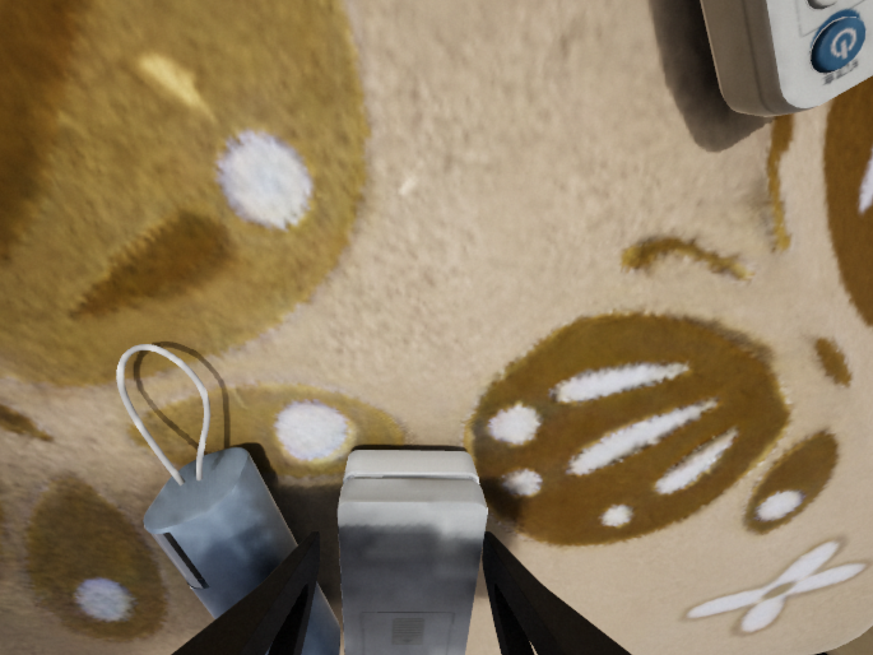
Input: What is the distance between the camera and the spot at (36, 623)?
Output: Measured from the camera, the spot at (36, 623) is 13 cm away.
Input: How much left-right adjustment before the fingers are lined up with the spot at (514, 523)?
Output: The arm's lateral step to align the jaws with the spot at (514, 523) is 5 cm to the right.
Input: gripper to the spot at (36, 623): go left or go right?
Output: In the photo, the spot at (36, 623) is found to the left of the gripper.
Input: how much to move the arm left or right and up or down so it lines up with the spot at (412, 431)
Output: Lining the jaws up with the spot at (412, 431) requires a translation of 0 cm to the right and 4 cm up.
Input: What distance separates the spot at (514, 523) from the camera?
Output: The camera sees the spot at (514, 523) at a depth of 13 cm.
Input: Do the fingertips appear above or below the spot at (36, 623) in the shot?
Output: The fingertips appear above the spot at (36, 623) in the shot.
